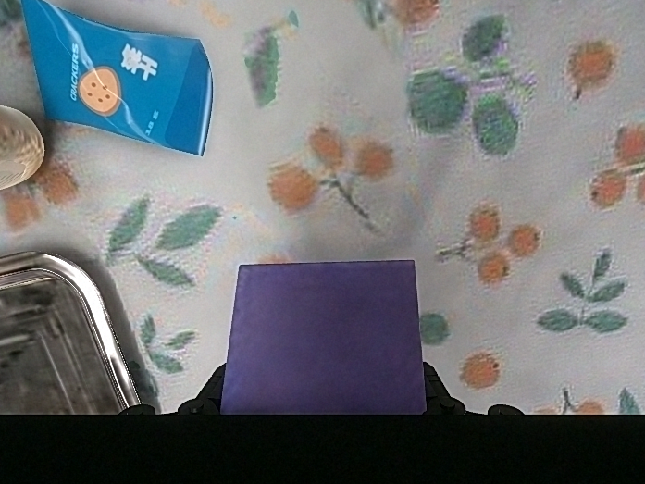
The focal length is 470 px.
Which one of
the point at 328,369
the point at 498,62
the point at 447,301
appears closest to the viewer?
the point at 328,369

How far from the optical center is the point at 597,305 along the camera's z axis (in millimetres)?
293

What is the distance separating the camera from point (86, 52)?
0.228 m

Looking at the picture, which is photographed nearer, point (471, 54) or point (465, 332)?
point (471, 54)

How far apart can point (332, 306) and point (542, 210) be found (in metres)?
0.168

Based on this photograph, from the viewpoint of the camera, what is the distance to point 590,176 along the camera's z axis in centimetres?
27.1

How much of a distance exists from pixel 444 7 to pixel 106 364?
27.8 centimetres

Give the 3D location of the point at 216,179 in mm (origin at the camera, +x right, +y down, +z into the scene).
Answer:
(-62, -36, 273)

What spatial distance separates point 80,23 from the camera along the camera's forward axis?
22.2 cm

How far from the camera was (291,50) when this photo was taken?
25.2 cm

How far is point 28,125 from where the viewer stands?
0.245 metres

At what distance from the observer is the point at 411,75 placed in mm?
255

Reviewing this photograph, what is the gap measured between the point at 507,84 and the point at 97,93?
8.50 inches

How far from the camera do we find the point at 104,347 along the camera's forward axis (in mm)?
282

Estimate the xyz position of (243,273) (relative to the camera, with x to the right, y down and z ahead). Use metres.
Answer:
(-0.031, 0.012, 0.184)

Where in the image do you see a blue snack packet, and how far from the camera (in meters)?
(152, 93), 0.247 meters

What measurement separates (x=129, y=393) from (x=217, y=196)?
0.133 metres

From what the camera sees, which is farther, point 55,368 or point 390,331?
point 55,368
